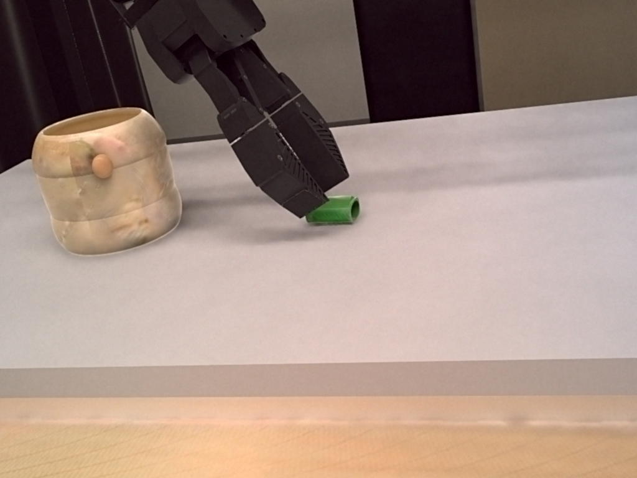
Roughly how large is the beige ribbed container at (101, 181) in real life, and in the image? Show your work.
Real size ≈ 10.3 cm
Opposite edges: (43, 198), (172, 165)
Size in the image = sqrt((172 - 43)^2 + (198 - 165)^2) = 133 px
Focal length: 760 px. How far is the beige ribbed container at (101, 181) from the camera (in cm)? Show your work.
Distance = focal length * real size / size in the image = 760 * 10.3 / 133 = 58.9 cm
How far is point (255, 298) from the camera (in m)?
0.484
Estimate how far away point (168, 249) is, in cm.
59.1
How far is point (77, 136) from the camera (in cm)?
57.2
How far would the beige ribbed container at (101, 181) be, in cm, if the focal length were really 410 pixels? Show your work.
Distance = focal length * real size / size in the image = 410 * 10.3 / 133 = 31.8 cm
